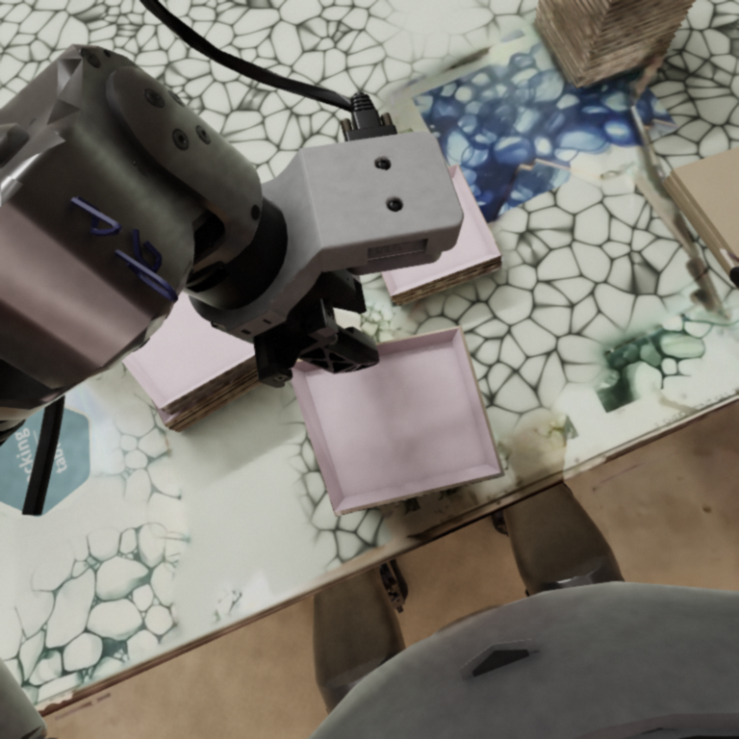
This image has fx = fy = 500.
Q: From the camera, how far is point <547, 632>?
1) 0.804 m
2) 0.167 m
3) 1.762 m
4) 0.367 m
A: 2
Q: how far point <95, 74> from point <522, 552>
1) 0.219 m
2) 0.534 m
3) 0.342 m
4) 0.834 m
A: 2
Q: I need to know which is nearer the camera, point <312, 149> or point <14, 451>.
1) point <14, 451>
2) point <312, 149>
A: 2
